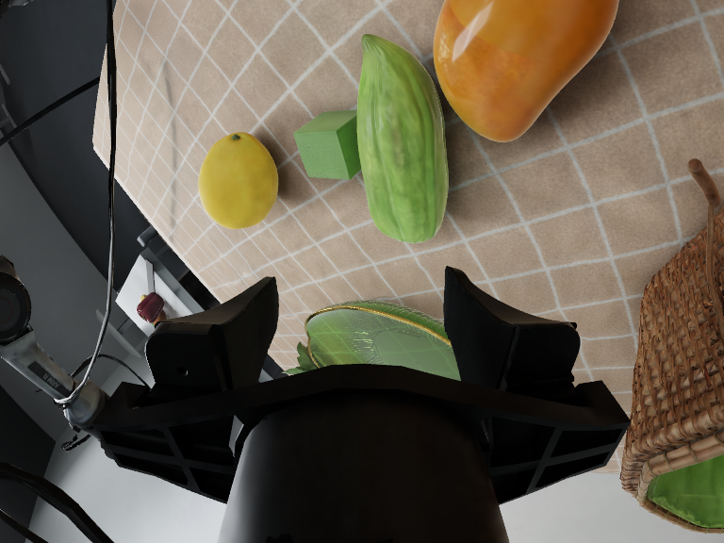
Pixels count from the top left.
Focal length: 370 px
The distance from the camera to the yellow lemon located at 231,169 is 255 mm.
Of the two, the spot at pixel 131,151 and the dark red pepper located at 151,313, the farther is the dark red pepper located at 151,313.
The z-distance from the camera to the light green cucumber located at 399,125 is 168 mm.
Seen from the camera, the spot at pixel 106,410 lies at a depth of 81 mm.
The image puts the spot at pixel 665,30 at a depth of 103 mm.
